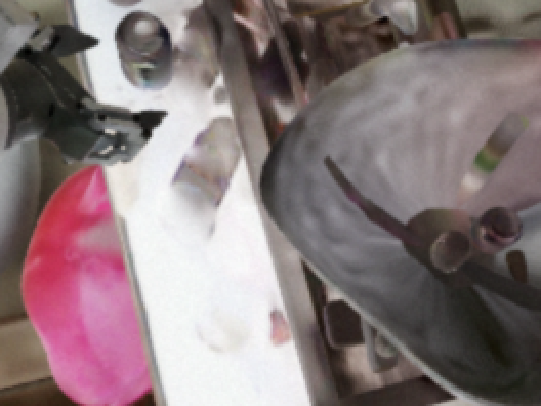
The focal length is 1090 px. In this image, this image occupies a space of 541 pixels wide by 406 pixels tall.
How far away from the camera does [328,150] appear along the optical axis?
784 millimetres

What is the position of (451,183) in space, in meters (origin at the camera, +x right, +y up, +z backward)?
(0.143, 0.015, -0.852)

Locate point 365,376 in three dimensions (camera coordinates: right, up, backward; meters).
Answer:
(0.083, -0.151, -0.941)

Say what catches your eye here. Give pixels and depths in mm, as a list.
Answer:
- dark domed cylinder [150,60]: 939 mm

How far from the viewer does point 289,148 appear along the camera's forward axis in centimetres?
73.8

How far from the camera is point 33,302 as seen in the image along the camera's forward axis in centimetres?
129.7

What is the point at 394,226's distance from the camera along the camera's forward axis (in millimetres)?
841

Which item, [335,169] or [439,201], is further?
[439,201]

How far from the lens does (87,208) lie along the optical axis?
1285 mm

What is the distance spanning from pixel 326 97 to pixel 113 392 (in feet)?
2.096

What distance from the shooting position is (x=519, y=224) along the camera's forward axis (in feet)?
2.578

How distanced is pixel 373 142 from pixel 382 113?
0.095 ft

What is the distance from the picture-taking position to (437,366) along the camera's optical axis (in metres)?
0.763

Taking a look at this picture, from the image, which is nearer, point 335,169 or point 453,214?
point 335,169

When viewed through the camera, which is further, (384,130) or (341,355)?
(341,355)

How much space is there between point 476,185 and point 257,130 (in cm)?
20.8

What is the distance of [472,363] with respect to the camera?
0.791 m

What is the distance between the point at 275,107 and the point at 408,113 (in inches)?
8.54
